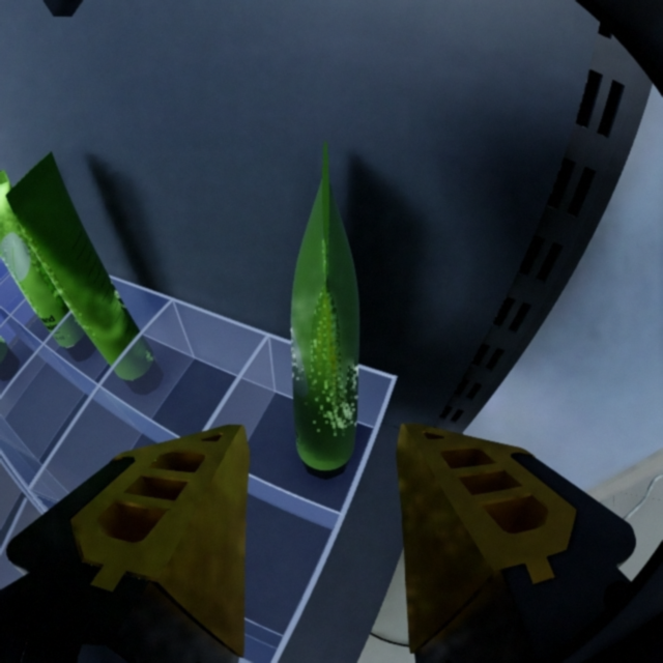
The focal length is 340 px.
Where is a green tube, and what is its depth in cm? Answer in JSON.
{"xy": [317, 425], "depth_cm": 10.1}
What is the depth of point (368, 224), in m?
0.101
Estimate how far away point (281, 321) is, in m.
0.155
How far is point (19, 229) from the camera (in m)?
0.125
